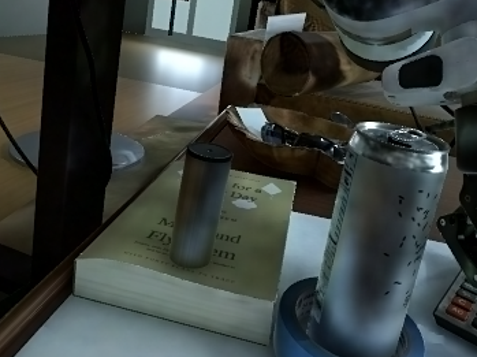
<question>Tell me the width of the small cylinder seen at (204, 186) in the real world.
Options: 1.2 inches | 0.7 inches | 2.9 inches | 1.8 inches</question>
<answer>1.2 inches</answer>
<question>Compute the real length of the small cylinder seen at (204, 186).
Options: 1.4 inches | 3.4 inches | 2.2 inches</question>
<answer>3.4 inches</answer>
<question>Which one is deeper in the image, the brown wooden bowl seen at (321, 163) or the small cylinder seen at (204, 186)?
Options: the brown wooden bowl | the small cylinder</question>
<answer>the brown wooden bowl</answer>
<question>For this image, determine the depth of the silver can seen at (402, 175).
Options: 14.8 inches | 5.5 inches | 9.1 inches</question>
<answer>9.1 inches</answer>
